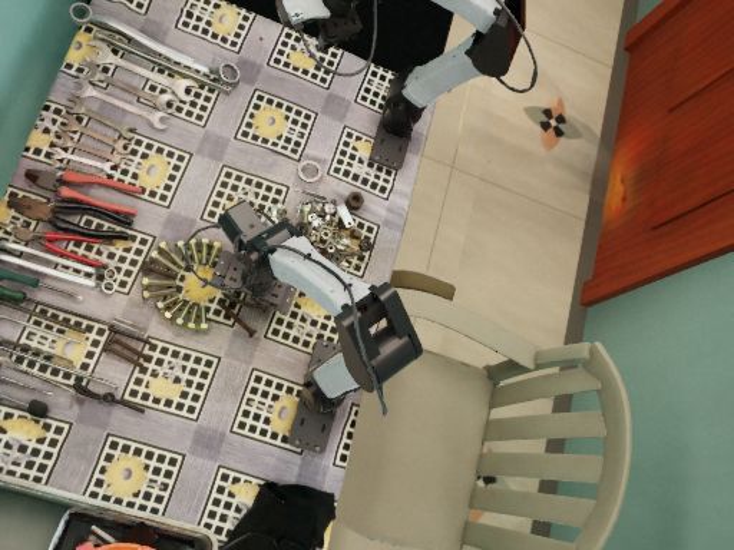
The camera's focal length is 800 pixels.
Prompt: How far does the camera sit from the black handled pliers seen at (36,208)?
A) 0.38 meters
B) 0.73 meters
C) 0.20 meters
D) 1.38 meters
Response: D) 1.38 meters

Prompt: Let me know the depth of the green screwdriver seen at (7,274).
A) 0.47 meters
B) 1.33 meters
C) 2.24 meters
D) 0.79 meters
Response: B) 1.33 meters

Prompt: What is the distance between the camera and pixel (65,79)?
A) 1.46 meters
B) 2.35 meters
Response: A) 1.46 meters

Prompt: is the orange handled pliers seen at (40,178) more distant from the lens than pixel (690,209)
A) Yes
B) No
Response: B) No

Prompt: Give the depth of pixel (225,430) relative to the camera.
A) 1.39 meters
B) 0.73 meters
C) 0.39 meters
D) 0.21 meters
Response: A) 1.39 meters

Prompt: Is it the case that pixel (671,122) is closer to the camera than pixel (351,206)?
A) Yes
B) No
Response: B) No

Prompt: distance camera pixel (720,290)
A) 1.22 meters
B) 1.91 meters
C) 3.00 meters
Response: B) 1.91 meters

